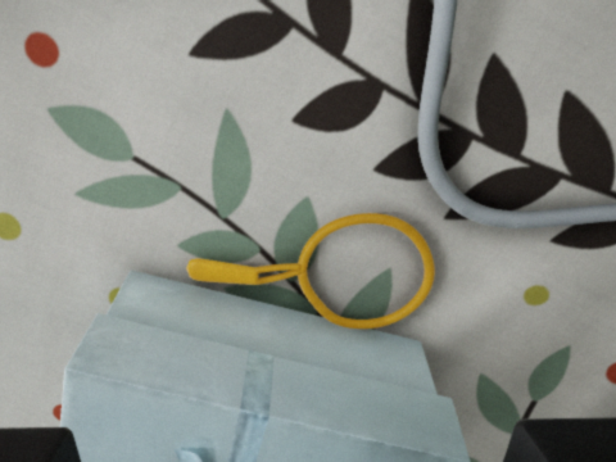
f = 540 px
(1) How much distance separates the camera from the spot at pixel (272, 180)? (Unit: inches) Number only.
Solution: 8.9
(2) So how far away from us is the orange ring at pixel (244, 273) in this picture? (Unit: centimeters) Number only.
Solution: 23.9
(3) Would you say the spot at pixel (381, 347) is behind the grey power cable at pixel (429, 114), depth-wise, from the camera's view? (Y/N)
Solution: Y
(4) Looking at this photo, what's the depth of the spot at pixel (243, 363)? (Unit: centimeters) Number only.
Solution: 20.7
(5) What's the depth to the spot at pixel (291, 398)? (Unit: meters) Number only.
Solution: 0.199
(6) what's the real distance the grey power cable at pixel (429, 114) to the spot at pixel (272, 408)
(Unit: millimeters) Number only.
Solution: 120
